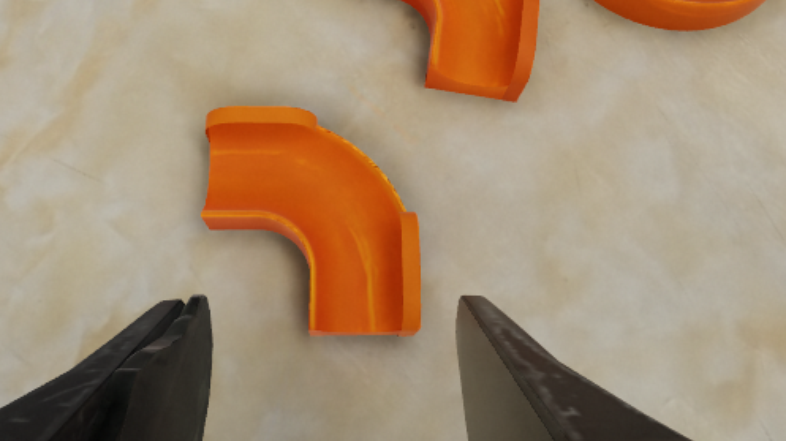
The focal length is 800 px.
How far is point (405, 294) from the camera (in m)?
0.218
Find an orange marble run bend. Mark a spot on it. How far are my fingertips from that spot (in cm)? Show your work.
Where the fingertips would meet: pixel (333, 300), depth ≈ 13.7 cm
Orange marble run bend: pixel (329, 185), depth ≈ 24.6 cm
Ahead = object depth - fingertip depth = 24.6 - 13.7 = 10.9 cm
Right of the fingertips ≈ -0.9 cm
Down from the fingertips ≈ -0.9 cm
Distance = √(ahead² + right² + down²) = √(10.9² + (-0.9)² + (-0.9)²) = 11.0 cm
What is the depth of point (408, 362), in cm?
23.8
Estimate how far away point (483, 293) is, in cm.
24.6
